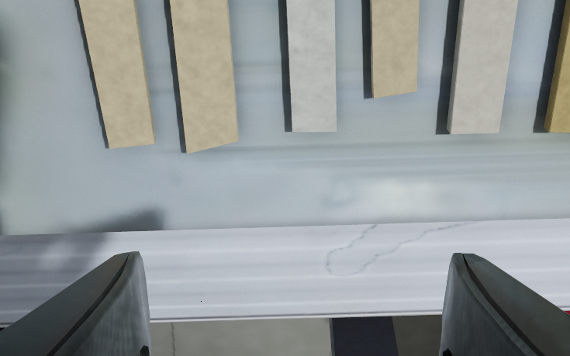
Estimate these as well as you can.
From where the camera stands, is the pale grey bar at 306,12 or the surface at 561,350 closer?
The surface at 561,350 sits closer.
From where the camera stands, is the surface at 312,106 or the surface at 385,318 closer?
The surface at 312,106 sits closer.
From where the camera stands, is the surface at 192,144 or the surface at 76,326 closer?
The surface at 76,326 sits closer.
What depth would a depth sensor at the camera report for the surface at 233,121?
About 0.189 m.
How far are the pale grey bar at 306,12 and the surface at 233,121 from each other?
I get 0.033 m.
